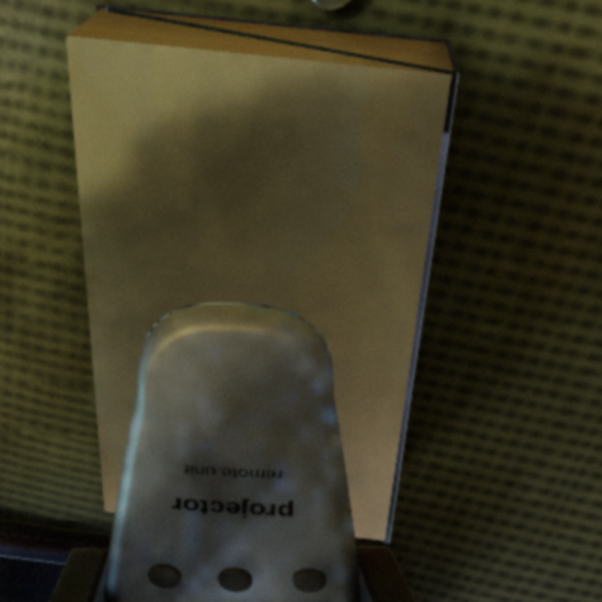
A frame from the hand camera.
Which is further into the scene, pixel <32, 230> or pixel <132, 524>?
Pixel <32, 230>.

Depth to pixel <551, 181>, please. Measure in cm.
28.5 cm.

please estimate depth for pixel <459, 97>
Measure in cm.
27.2 cm.

What's the depth of pixel <17, 494> in this frame? Measure in cm.
36.4 cm.

Work out how far pixel <527, 94> is from the camera's viewpoint. Measure in cm.
27.1 cm.

